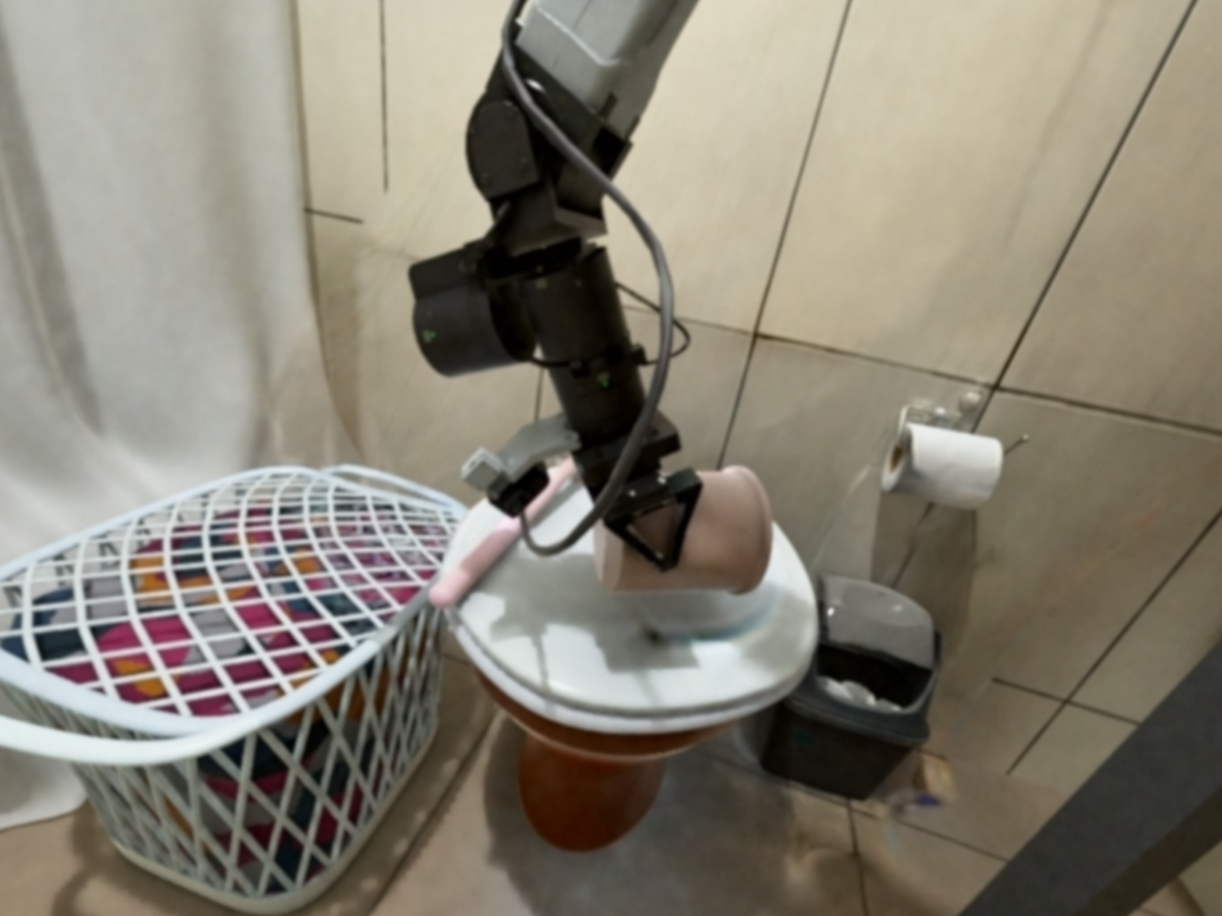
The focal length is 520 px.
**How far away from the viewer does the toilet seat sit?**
Around 373 millimeters.

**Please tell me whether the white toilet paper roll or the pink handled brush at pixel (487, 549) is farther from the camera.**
The white toilet paper roll, I'd say.

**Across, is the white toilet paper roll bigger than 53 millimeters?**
Yes

